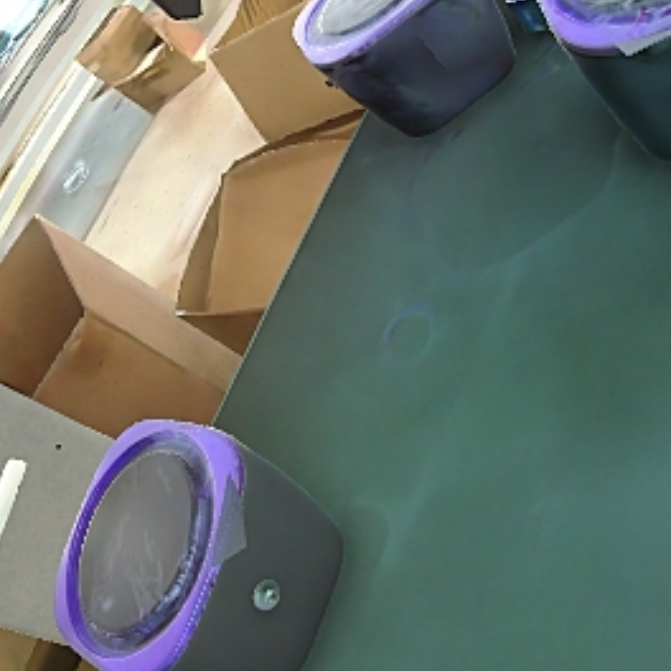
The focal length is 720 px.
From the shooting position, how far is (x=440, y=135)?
0.541 meters

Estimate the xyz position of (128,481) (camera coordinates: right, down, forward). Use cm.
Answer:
(-11.7, 8.1, 38.8)

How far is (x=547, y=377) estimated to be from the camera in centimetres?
37.6

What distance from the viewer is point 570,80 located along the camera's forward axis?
1.576 feet

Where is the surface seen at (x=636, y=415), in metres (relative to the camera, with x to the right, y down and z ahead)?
(0.149, 0.035, 0.331)

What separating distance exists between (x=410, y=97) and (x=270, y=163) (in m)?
0.748

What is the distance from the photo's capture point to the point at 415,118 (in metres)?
0.527

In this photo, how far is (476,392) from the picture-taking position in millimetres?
401

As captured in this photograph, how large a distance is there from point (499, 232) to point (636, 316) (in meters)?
0.120

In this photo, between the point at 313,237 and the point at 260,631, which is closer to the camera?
the point at 260,631

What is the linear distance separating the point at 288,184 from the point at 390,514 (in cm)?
92.5

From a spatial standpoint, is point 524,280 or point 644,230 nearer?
point 644,230

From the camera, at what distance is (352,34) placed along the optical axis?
0.491 meters

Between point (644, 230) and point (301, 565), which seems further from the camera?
point (644, 230)

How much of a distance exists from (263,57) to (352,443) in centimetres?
83.0

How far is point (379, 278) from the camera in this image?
503 millimetres

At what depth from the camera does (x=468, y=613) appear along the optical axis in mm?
333

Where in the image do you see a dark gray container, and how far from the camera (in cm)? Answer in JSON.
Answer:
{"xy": [283, 616], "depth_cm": 34.9}
